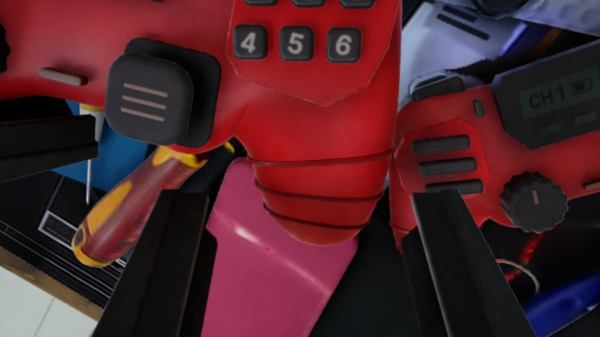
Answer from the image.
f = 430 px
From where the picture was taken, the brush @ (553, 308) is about 233mm away.
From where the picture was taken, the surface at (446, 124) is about 165mm away.
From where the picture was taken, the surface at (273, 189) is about 121mm away.
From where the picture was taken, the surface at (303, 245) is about 231mm away.
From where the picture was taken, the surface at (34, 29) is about 98mm away.
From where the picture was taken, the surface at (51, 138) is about 110mm away.
